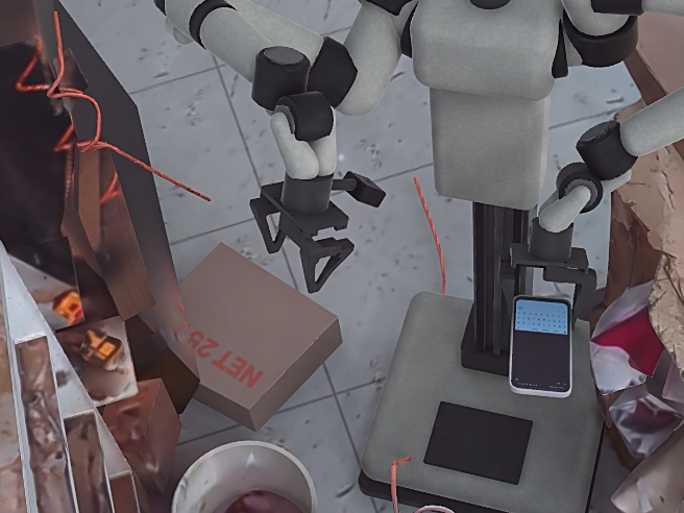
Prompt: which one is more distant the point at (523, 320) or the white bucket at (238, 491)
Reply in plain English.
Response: The white bucket at (238, 491), by depth.

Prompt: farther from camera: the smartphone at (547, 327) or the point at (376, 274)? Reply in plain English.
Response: The point at (376, 274), it's more distant.

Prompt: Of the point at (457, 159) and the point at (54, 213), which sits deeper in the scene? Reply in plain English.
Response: Looks like the point at (54, 213).

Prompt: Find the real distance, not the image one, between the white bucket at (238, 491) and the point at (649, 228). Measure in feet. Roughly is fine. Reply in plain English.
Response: That's roughly 4 feet.

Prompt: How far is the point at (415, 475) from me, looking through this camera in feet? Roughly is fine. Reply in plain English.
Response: 8 feet from the camera.

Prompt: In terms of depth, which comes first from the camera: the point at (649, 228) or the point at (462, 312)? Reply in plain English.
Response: The point at (649, 228), by the look of it.

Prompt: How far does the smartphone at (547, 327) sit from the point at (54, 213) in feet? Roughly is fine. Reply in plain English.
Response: Roughly 3 feet.

